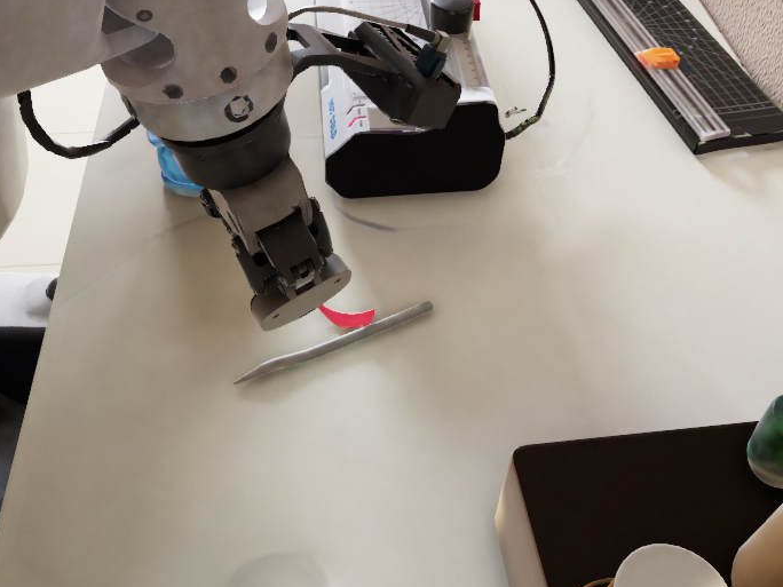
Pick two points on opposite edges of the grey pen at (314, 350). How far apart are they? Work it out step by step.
Physical span ≈ 14.7 cm
Endpoints: (234, 381), (432, 306)
Span in the image = √((432 − 234)² + (381 − 306)²) = 212 px
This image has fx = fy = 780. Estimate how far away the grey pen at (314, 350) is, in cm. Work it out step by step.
Distance from the camera = focal length × physical span ÷ span in the image = 780 × 14.7 ÷ 212 = 54.1 cm
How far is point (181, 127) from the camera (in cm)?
32.6
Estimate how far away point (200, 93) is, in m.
0.307
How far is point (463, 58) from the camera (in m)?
0.619
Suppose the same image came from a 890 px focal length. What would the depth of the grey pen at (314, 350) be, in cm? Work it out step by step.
Distance from the camera = focal length × physical span ÷ span in the image = 890 × 14.7 ÷ 212 = 61.7 cm
